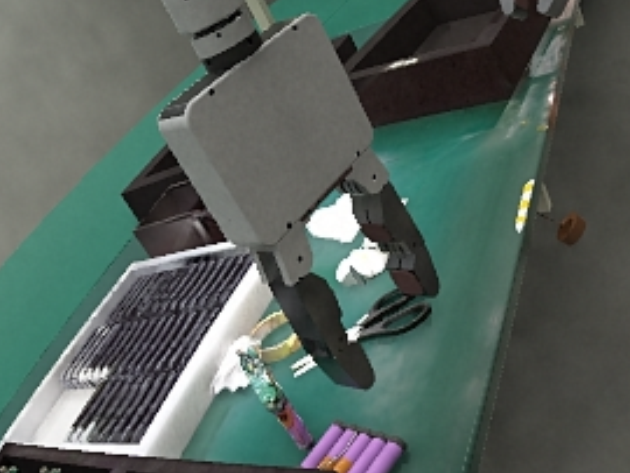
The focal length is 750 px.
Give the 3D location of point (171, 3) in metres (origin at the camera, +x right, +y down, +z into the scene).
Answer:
(-0.105, -0.165, 0.511)

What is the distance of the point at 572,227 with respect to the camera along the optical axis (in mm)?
1042

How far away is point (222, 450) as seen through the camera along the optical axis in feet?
2.91

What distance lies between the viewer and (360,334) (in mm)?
928

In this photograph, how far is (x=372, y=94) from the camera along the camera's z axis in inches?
58.01

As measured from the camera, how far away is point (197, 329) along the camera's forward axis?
3.489 ft

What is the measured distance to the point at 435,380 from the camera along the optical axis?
80.7cm

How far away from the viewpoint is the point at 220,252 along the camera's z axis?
123.4 cm

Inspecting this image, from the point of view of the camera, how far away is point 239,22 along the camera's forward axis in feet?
1.72

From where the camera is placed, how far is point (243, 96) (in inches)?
21.03
